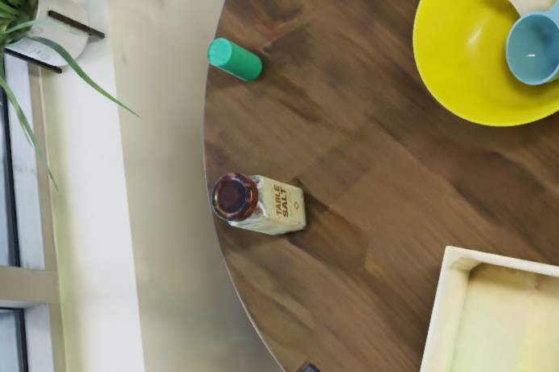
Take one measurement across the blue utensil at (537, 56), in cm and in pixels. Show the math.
True size ≈ 6.8 cm
Opposite edges: (530, 85), (552, 6)
Size in pixels = √((552 − 530)² + (85 − 6)²) = 82 px
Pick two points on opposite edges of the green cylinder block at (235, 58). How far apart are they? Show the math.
True size ≈ 2.8 cm
Opposite edges: (228, 72), (241, 47)
Size in pixels = √((241 − 228)² + (72 − 47)²) = 28 px
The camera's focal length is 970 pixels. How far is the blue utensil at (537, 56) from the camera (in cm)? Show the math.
Depth = focal length × true size / size in pixels = 970 × 6.8 / 82 = 80.4 cm
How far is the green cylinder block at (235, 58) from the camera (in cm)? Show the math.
Depth = focal length × true size / size in pixels = 970 × 2.8 / 28 = 97.0 cm
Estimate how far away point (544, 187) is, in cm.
84.9
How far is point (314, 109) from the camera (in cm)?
97.2
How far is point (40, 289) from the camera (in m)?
1.332
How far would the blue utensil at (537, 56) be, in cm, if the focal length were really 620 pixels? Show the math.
Depth = focal length × true size / size in pixels = 620 × 6.8 / 82 = 51.4 cm
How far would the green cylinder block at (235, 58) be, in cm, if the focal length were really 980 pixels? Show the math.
Depth = focal length × true size / size in pixels = 980 × 2.8 / 28 = 98.0 cm
